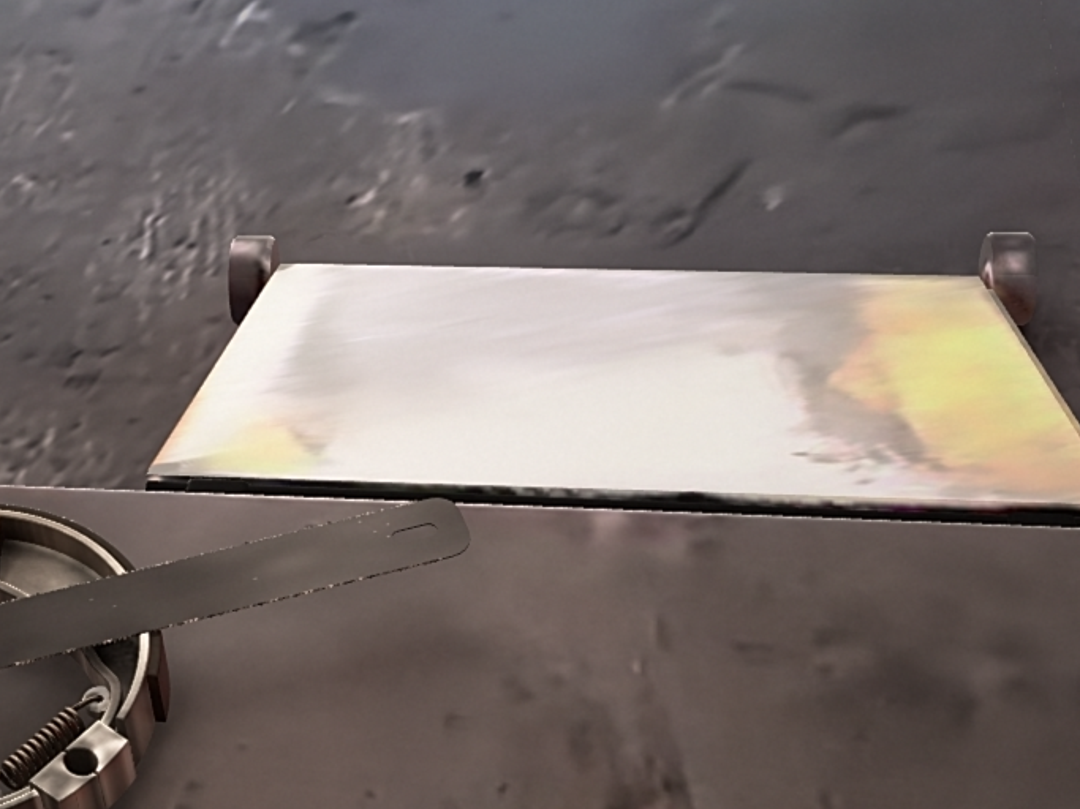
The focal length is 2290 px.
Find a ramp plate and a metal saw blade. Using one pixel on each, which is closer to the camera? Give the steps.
Ramp plate: at (827, 430), depth ~ 73.6 cm
Metal saw blade: at (10, 640), depth ~ 61.7 cm
Comparison: 61.7 < 73.6
Closer to the camera: metal saw blade
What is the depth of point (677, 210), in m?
1.043
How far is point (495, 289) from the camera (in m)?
0.948
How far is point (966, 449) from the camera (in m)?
0.712
